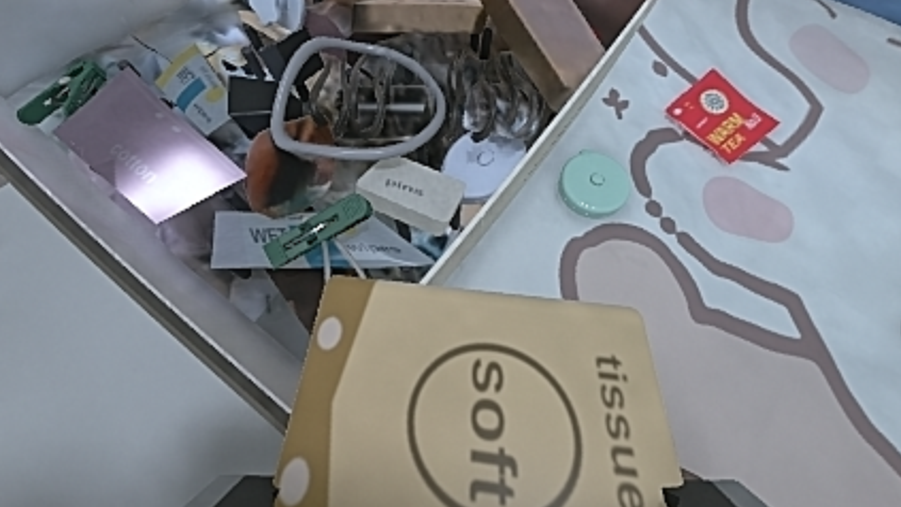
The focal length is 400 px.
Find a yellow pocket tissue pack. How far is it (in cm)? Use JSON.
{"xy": [390, 461], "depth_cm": 7.2}
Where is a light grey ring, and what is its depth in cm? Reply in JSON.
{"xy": [407, 62], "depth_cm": 23.0}
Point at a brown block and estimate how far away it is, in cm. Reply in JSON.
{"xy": [557, 26], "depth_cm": 23.3}
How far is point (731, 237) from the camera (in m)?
0.28
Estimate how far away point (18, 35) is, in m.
0.22
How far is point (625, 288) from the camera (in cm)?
26.2
